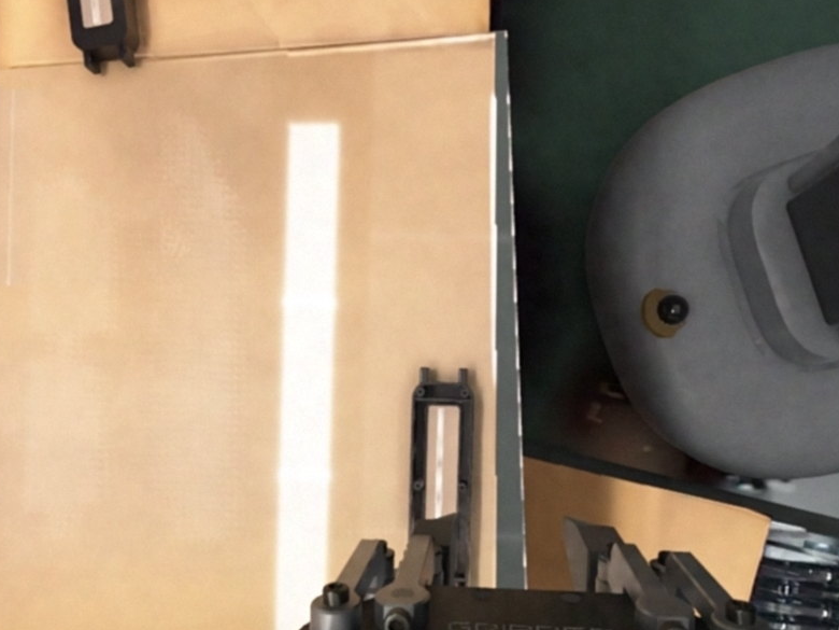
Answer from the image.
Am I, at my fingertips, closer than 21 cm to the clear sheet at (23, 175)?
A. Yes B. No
B
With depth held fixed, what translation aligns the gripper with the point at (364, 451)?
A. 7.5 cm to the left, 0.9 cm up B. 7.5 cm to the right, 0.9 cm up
A
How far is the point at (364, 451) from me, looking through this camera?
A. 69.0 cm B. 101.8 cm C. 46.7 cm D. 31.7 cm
D
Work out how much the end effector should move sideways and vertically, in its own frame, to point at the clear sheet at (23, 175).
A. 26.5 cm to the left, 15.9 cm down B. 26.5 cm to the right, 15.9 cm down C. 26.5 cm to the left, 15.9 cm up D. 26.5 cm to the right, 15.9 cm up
C
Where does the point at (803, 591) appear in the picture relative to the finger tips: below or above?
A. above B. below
B
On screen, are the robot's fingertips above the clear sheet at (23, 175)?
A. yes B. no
B
